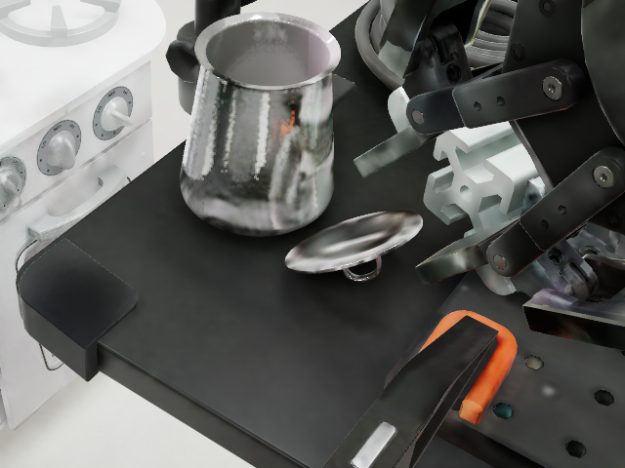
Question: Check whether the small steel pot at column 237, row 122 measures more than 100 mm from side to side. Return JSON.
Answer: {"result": false}

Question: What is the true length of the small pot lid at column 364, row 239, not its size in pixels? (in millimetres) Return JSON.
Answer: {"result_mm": 48}

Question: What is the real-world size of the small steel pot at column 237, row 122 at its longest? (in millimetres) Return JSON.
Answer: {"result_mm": 87}

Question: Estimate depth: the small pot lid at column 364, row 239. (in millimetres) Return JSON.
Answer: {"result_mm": 382}

